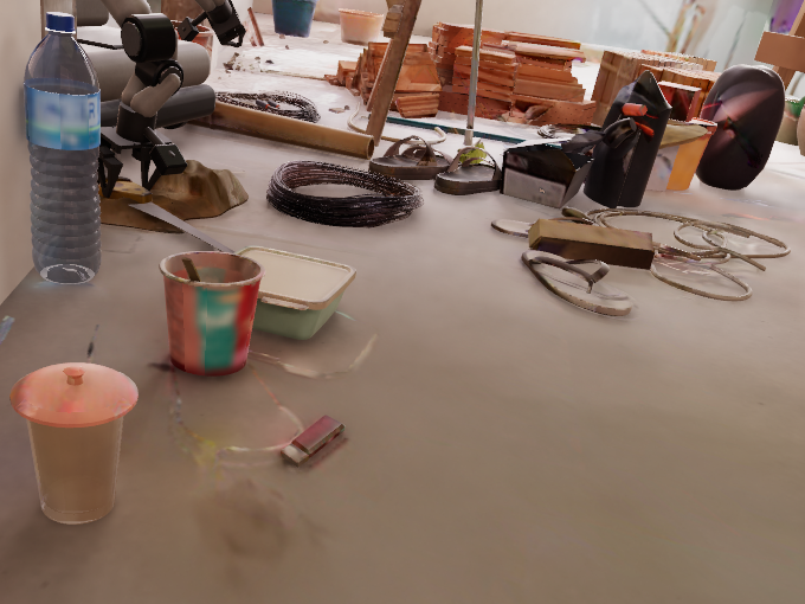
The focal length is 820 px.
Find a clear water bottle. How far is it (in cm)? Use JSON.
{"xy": [75, 128], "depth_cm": 95.0}
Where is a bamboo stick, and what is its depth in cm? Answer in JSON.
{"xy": [342, 146], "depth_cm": 188.3}
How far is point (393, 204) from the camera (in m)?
1.445
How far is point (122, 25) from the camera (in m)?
1.188
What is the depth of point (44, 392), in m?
0.587
